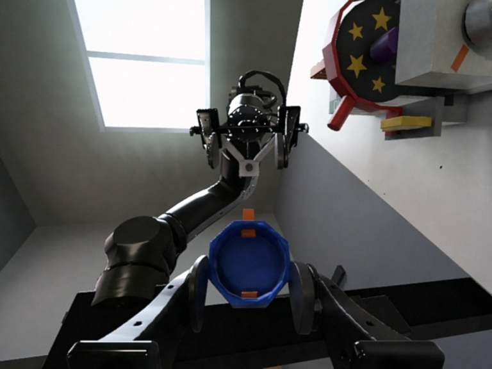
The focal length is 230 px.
Input: What distance is the blue octagonal cylinder from the camera at?
Output: About 18.6cm.
Input: i wonder if the blue octagonal cylinder is wider than 13cm
(Y/N)
Output: N.
